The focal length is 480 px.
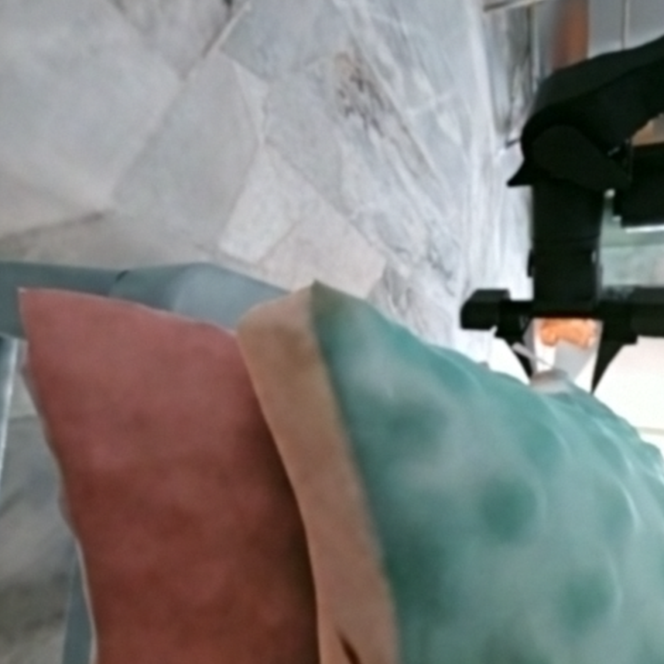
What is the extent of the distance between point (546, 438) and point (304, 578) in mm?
70

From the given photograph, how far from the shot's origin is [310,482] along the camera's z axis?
0.282 ft

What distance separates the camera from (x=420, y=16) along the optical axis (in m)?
1.148

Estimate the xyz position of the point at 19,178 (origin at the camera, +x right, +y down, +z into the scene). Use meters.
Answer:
(-0.259, -0.123, 0.422)

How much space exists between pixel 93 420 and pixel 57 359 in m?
0.017

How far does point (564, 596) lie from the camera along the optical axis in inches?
3.01

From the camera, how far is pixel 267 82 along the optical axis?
2.268ft

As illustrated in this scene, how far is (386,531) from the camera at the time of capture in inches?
2.94

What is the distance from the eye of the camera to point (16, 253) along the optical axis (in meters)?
0.419

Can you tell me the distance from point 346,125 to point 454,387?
0.870m

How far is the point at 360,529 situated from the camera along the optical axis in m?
0.076

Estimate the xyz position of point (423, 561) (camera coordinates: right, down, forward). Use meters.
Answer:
(0.015, 0.037, 0.073)

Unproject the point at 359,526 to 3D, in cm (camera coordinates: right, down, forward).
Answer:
(0.5, 3.3, 7.6)

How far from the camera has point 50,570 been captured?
438 millimetres

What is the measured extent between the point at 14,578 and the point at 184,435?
0.423 m

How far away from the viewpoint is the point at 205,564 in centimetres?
11.3
